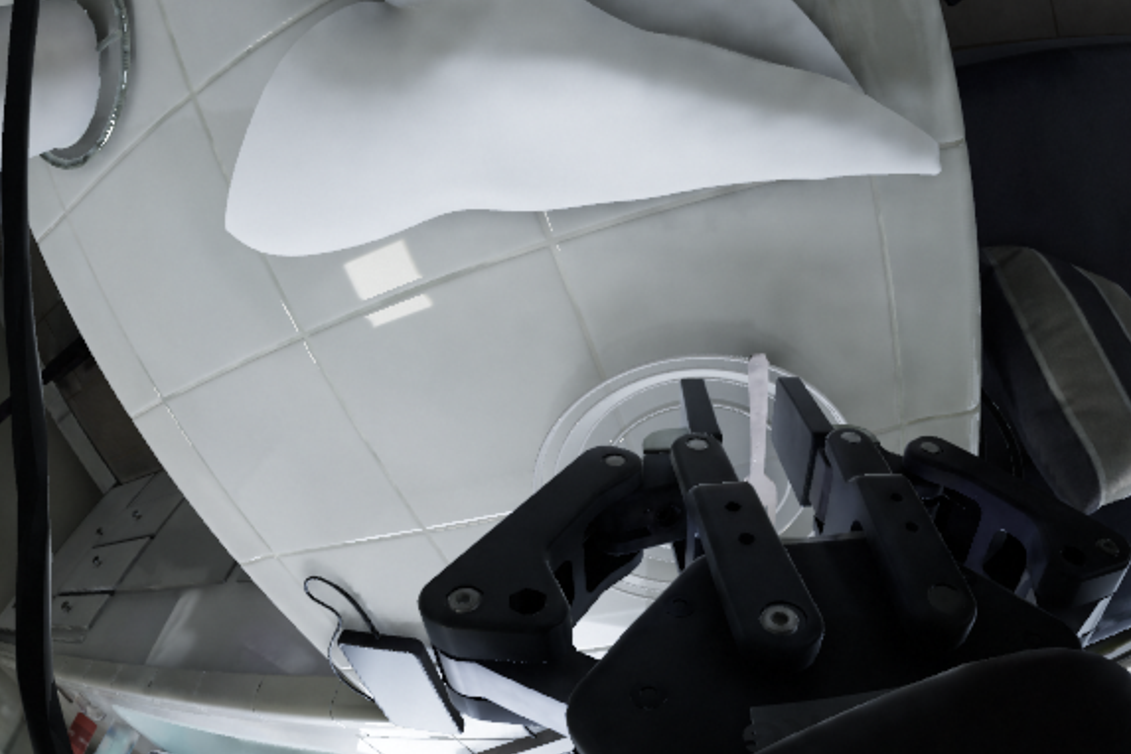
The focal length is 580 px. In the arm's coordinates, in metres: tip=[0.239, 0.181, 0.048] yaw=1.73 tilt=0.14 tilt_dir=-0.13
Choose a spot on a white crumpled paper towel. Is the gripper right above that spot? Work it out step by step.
White crumpled paper towel: pixel (535, 64)
Spot straight below the gripper: (705, 277)
Gap right in the picture ~ -0.064 m
Gap up in the picture ~ 0.099 m
Picture right, in the arm's axes = (cos(yaw), sin(yaw)) = (cos(1.73), sin(1.73)) = (-0.159, 0.987)
Picture up, in the arm's axes = (-sin(yaw), cos(yaw)) = (-0.987, -0.159)
Move = gap right * picture right + gap up * picture up = -0.064 * (-0.159, 0.987) + 0.099 * (-0.987, -0.159) = (-0.088, -0.079) m
Goal = tip + move = (0.239, 0.181) + (-0.088, -0.079) = (0.151, 0.102) m
Length of the move = sqrt((-0.088)**2 + (-0.079)**2) = 0.118 m
Lined up (within 0.02 m)? 0.118 >= 0.02, so no
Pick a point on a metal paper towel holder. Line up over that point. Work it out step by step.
Metal paper towel holder: pixel (121, 34)
Spot straight below the gripper: (705, 277)
Gap right in the picture ~ -0.308 m
Gap up in the picture ~ 0.168 m
Picture right, in the arm's axes = (cos(yaw), sin(yaw)) = (cos(1.73), sin(1.73)) = (-0.159, 0.987)
Picture up, in the arm's axes = (-sin(yaw), cos(yaw)) = (-0.987, -0.159)
Move = gap right * picture right + gap up * picture up = -0.308 * (-0.159, 0.987) + 0.168 * (-0.987, -0.159) = (-0.117, -0.331) m
Goal = tip + move = (0.239, 0.181) + (-0.117, -0.331) = (0.122, -0.150) m
Length of the move = sqrt((-0.117)**2 + (-0.331)**2) = 0.351 m
Lined up before the move (within 0.02 m)? 0.351 >= 0.02, so no
